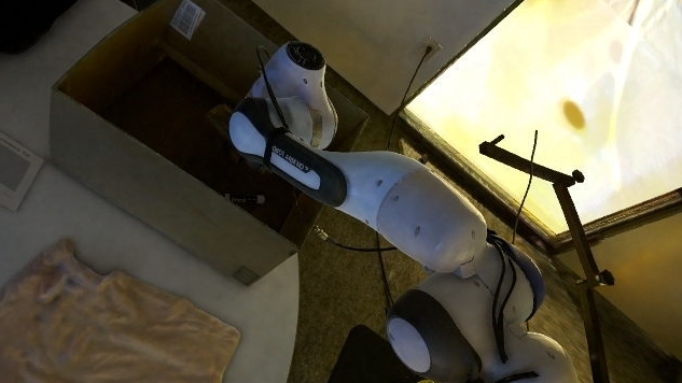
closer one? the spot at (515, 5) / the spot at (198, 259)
The spot at (198, 259)
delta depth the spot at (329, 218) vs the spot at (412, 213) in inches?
58.3 in
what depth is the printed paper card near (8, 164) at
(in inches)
34.1 in
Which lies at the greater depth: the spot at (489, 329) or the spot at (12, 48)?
The spot at (12, 48)
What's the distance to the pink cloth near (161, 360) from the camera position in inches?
33.8 in
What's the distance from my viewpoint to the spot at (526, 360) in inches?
20.7 in
